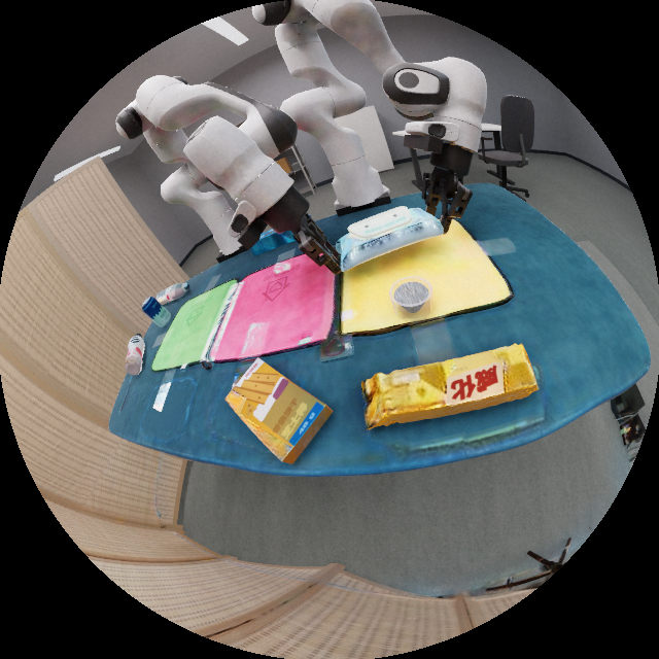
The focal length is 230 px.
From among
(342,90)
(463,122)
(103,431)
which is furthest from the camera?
(103,431)

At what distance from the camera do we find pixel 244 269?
0.66m

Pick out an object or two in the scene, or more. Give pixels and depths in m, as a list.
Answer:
- yellow biscuit pack (383, 405): 0.225 m
- orange snack box (292, 424): 0.259 m
- pink mat (269, 325): 0.432 m
- light blue wet wipes pack (412, 227): 0.339 m
- green mat (198, 344): 0.498 m

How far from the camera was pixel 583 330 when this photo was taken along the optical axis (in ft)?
0.61

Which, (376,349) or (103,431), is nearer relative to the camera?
(376,349)

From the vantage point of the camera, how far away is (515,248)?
12.74 inches

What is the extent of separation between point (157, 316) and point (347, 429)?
0.75 metres

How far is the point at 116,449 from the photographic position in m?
0.67

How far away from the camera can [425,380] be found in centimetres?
22.0

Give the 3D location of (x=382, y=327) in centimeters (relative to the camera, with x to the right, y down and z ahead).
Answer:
(7.8, -0.2, 33.1)

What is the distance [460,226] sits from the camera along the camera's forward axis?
1.365 feet

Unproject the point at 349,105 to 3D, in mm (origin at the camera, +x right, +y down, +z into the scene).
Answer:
(54, -603, 404)

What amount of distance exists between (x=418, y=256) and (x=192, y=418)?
1.747 ft

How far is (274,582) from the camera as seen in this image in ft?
1.29

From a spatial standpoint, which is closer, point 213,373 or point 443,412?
point 443,412

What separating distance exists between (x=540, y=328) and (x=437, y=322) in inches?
6.36

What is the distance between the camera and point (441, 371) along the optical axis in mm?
219

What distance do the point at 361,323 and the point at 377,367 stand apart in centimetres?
8.0
